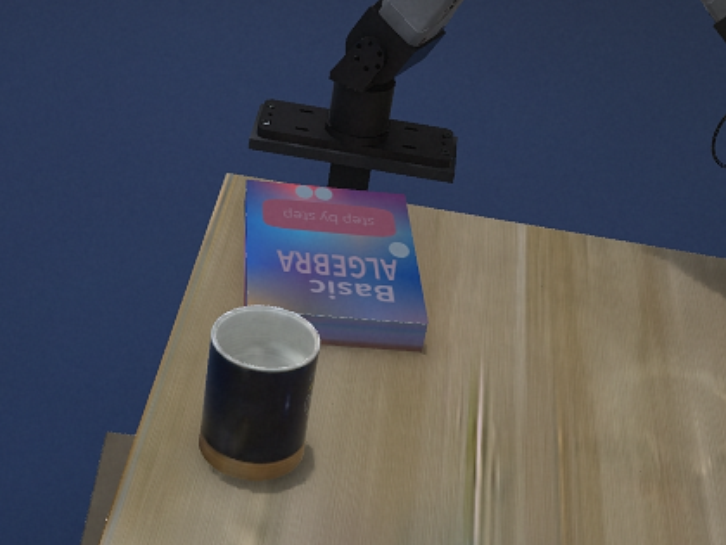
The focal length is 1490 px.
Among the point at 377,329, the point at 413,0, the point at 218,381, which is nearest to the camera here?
the point at 218,381

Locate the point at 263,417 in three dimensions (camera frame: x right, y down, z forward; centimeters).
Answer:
(-7.1, 10.3, 105.5)

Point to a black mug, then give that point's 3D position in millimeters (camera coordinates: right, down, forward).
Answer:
[277,403], at (-60, 93, 1051)

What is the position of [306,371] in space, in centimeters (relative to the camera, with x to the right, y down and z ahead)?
(-4.0, 7.0, 105.1)

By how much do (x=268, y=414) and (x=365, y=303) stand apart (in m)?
0.22

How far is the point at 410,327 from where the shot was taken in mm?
1234

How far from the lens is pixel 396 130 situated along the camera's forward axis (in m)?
1.53

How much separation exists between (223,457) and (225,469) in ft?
0.03

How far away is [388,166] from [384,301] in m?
0.28

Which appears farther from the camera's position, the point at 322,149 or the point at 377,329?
the point at 322,149

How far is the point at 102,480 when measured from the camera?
146.1 cm

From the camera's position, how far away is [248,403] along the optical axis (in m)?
1.05

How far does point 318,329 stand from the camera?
1.23 m

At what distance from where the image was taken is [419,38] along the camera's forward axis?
4.621ft

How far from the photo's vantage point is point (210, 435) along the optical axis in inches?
42.65

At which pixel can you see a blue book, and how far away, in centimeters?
[320,250], 130.3 centimeters

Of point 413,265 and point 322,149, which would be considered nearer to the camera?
point 413,265

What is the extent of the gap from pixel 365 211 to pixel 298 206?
0.06m

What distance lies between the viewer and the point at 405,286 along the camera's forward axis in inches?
50.20
